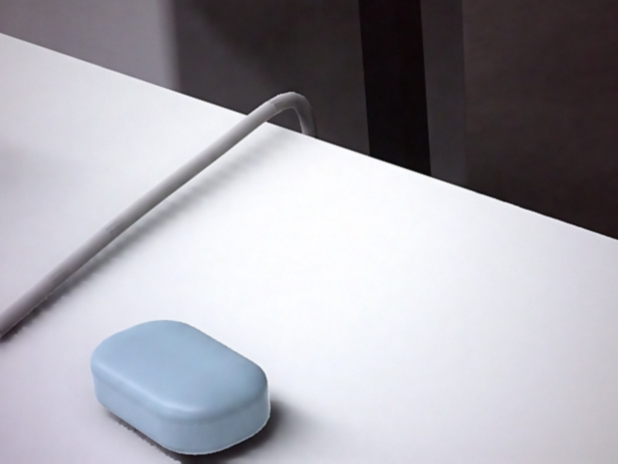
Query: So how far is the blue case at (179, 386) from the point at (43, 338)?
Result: 100 mm
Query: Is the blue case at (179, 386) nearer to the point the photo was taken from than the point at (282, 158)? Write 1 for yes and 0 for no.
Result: 1
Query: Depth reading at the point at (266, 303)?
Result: 808 mm
